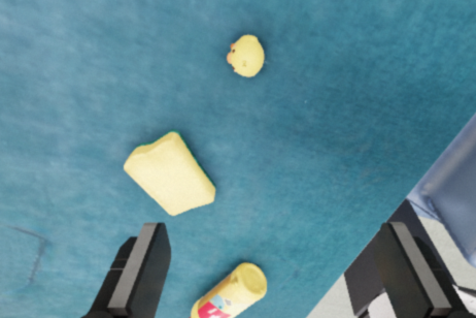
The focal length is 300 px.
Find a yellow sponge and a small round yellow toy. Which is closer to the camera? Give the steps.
Yellow sponge: pixel (179, 186), depth ≈ 36.9 cm
Small round yellow toy: pixel (243, 56), depth ≈ 27.3 cm
Depths: 27.3 < 36.9
Closer: small round yellow toy
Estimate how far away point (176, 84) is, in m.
0.319
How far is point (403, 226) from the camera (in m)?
0.114
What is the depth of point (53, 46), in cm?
29.7
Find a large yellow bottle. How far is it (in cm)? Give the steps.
Position in the image: (222, 308)
Edges: (216, 286), (239, 313)
Apparent size = √((239 - 216)² + (313 - 286)²) = 35 px
Actual size ≈ 5.7 cm
Depth = focal length × actual size / apparent size = 300 × 5.7 / 35 = 48.9 cm
